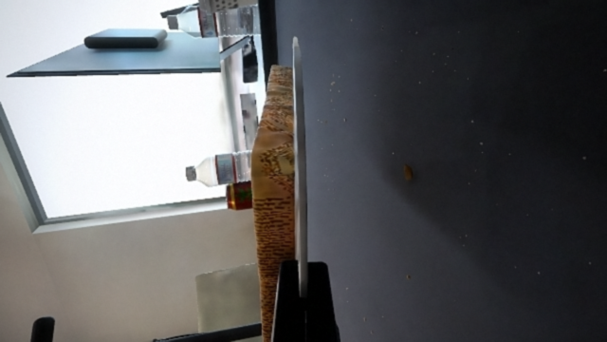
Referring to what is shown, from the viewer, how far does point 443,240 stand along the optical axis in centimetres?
13.5

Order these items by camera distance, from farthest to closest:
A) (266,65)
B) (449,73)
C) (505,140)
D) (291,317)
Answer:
(266,65)
(449,73)
(505,140)
(291,317)

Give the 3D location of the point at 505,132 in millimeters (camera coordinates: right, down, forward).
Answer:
(61, -12, 97)

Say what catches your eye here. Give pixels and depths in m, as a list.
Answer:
- bread slice (281,214): 0.081 m
- water bottle (214,176): 0.634 m

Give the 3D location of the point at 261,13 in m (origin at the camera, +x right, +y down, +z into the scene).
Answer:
(-0.067, -0.250, 0.513)

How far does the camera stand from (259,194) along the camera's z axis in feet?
0.255

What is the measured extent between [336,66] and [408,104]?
0.112m

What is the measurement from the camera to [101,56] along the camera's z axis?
63.7 centimetres

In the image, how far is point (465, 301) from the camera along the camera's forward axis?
125 millimetres

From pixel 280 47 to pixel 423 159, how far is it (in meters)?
0.424

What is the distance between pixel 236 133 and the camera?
196.9 cm

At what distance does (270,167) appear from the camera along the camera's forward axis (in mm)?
75

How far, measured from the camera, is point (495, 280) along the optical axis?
108 mm

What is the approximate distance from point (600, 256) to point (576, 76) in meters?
0.042

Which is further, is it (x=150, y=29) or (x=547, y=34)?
(x=150, y=29)

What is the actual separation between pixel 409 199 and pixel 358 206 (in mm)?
77

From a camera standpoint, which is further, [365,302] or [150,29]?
[150,29]

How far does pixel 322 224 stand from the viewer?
0.354 meters
